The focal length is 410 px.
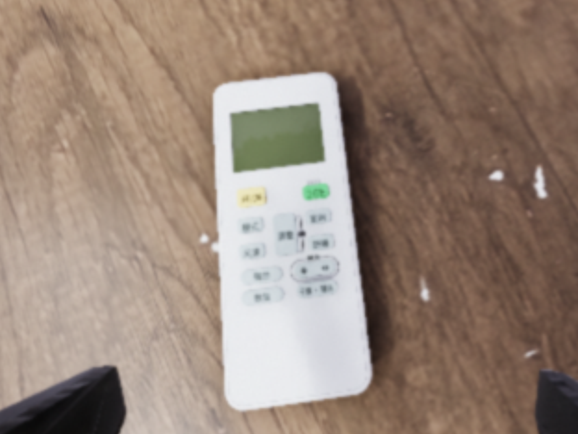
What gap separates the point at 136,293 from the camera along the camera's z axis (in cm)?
19.4

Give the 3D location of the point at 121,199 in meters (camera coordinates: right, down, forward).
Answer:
(-0.067, -0.010, 0.203)

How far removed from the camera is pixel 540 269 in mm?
160

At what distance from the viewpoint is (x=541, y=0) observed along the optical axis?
0.580ft

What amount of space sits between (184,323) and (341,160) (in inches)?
3.69

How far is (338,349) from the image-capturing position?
0.512 ft

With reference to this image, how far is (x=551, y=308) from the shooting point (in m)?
0.157

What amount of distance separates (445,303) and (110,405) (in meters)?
0.121

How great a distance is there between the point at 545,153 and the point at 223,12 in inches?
6.72

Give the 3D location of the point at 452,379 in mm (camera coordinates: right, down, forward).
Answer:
(70, 64, 161)

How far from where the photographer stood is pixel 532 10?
177mm

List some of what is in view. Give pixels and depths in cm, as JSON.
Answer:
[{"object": "white remote control", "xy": [276, 258], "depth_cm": 16.6}]

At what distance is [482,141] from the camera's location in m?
0.173

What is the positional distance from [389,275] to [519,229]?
0.199ft

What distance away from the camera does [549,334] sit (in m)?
0.156
